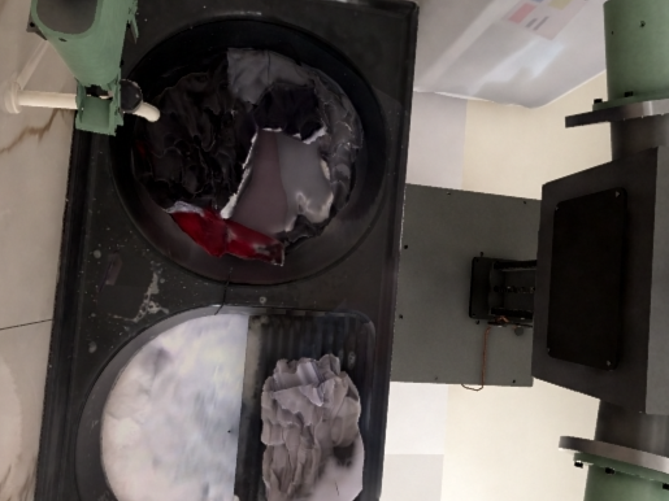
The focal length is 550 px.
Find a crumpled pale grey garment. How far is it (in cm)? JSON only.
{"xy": [312, 479], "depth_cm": 90.7}
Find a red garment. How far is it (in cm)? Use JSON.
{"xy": [195, 221], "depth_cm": 98.2}
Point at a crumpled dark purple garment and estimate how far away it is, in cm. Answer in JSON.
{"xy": [281, 110], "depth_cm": 97.8}
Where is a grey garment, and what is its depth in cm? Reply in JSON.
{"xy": [308, 191], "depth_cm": 103.5}
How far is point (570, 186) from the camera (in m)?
0.705
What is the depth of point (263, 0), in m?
0.951
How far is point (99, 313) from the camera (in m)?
0.874
